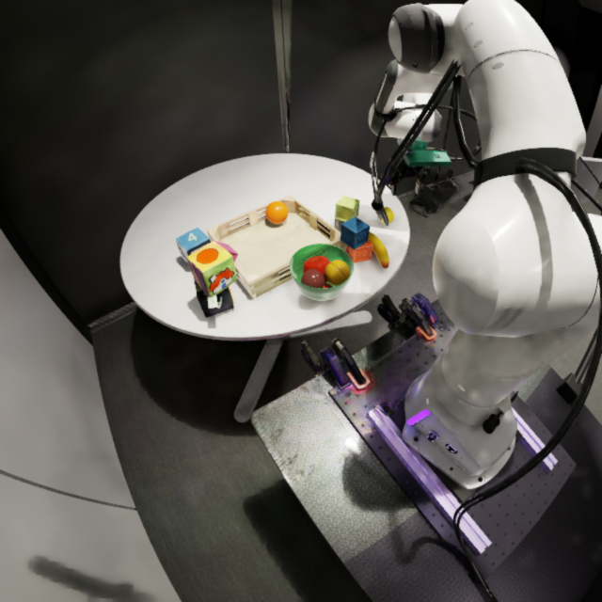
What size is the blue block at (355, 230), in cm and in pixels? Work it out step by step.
Actual size: about 7.5 cm
Endpoints: (346, 244), (362, 221)
Size in pixels = sqrt((362 - 346)^2 + (244 - 221)^2) = 28 px
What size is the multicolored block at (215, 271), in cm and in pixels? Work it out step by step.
Actual size: about 10.4 cm
Endpoints: (201, 248), (225, 288)
Size in pixels = sqrt((225 - 201)^2 + (288 - 248)^2) = 47 px
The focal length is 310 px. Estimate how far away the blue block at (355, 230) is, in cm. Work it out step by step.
Depth = focal length * actual size / size in pixels = 310 * 7.5 / 28 = 83.0 cm
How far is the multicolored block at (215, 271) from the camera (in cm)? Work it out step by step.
Depth = focal length * actual size / size in pixels = 310 * 10.4 / 47 = 68.6 cm
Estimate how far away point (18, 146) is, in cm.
80.5
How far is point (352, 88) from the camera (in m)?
1.478
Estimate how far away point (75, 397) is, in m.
1.053
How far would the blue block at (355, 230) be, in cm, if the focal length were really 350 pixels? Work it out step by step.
Depth = focal length * actual size / size in pixels = 350 * 7.5 / 28 = 93.8 cm
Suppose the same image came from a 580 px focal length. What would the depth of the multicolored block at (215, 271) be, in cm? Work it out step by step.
Depth = focal length * actual size / size in pixels = 580 * 10.4 / 47 = 128.3 cm
